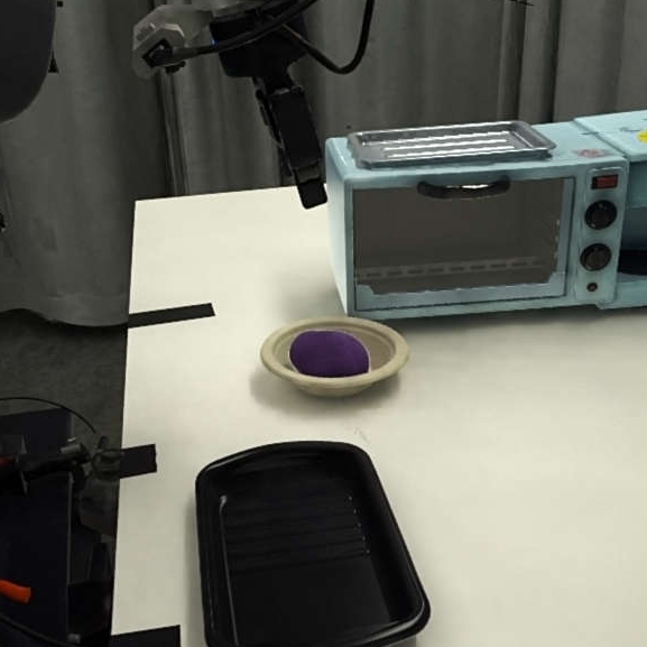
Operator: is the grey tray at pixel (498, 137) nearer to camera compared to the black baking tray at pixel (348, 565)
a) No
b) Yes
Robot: a
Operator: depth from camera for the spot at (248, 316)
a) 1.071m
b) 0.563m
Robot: a
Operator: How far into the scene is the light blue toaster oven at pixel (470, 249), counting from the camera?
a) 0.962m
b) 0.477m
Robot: a
